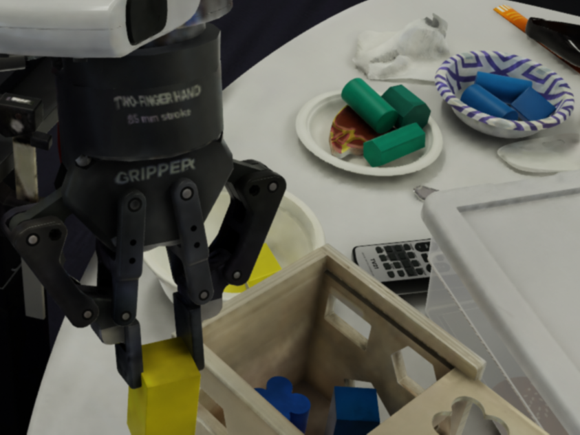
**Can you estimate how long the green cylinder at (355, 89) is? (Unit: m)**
approx. 0.066 m

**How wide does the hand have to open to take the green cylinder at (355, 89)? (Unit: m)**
approx. 0.029 m

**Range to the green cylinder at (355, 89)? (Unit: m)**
approx. 1.041 m

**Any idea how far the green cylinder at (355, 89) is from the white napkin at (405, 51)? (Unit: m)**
approx. 0.156 m

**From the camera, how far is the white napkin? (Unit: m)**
approx. 1.167 m

